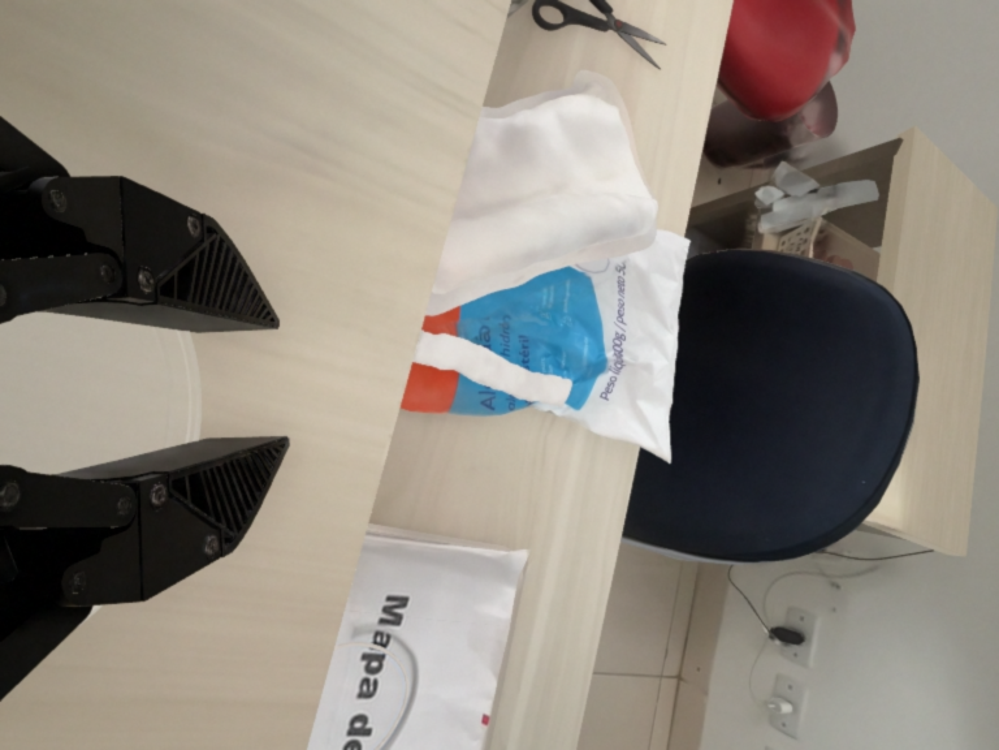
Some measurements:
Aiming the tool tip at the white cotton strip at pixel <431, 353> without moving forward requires 1.4 centimetres right and 1.8 centimetres up.
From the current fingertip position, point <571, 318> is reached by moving 13.1 centimetres right, 5.4 centimetres up and 38.4 centimetres forward.
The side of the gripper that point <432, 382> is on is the right.
